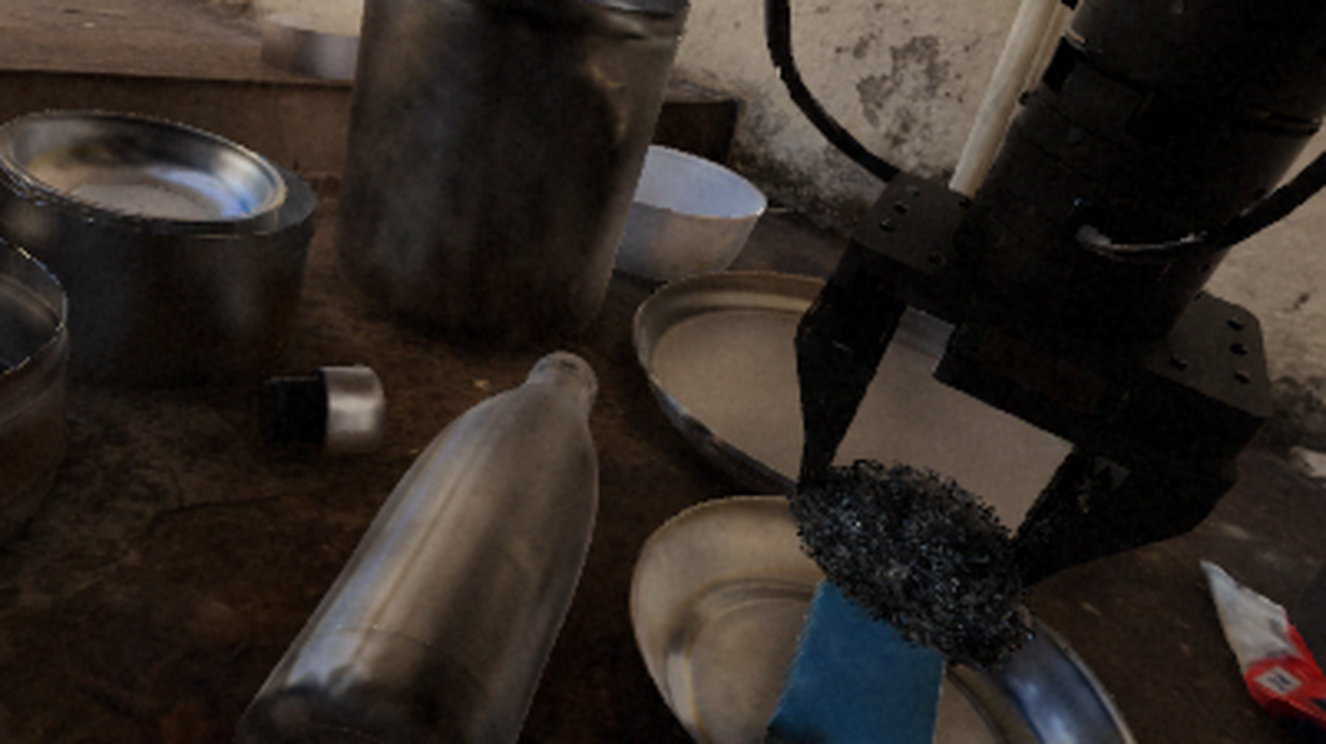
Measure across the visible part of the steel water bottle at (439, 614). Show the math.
Real size ~ 6.4 cm
Edge pixels: (337, 576), (548, 655)
Size in the image = sqrt((548 - 337)**2 + (655 - 576)**2) = 225 px
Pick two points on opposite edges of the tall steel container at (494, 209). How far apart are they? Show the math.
Real size ~ 15.9 cm
Edge pixels: (350, 102), (640, 175)
Size in the image = sqrt((640 - 350)**2 + (175 - 102)**2) = 299 px
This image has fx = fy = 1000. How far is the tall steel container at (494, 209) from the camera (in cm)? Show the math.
Distance from the camera = focal length * real size / size in the image = 1000 * 15.9 / 299 = 53.2 cm
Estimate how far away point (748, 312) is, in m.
0.669
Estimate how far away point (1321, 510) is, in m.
0.576
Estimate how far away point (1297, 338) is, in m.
0.629
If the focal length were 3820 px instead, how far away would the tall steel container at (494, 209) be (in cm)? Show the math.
Distance from the camera = focal length * real size / size in the image = 3820 * 15.9 / 299 = 203.1 cm
